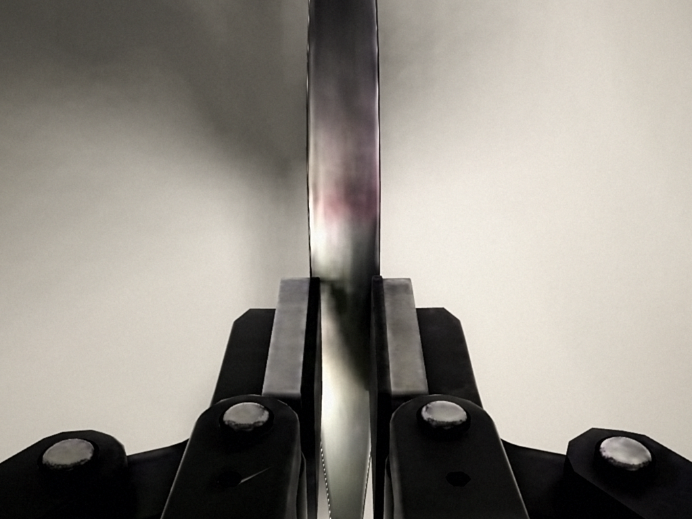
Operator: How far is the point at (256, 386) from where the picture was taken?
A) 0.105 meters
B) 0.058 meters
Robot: A) 0.105 meters
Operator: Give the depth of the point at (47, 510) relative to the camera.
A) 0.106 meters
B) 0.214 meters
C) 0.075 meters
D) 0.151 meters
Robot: C) 0.075 meters
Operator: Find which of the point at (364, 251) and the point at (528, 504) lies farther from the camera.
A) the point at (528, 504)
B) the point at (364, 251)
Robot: B) the point at (364, 251)
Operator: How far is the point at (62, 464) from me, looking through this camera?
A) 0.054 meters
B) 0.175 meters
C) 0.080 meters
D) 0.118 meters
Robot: C) 0.080 meters
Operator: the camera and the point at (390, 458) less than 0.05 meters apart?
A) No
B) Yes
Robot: A) No
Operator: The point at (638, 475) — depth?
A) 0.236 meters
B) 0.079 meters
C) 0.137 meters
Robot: B) 0.079 meters
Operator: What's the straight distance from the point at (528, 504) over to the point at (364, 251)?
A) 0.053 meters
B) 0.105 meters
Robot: A) 0.053 meters
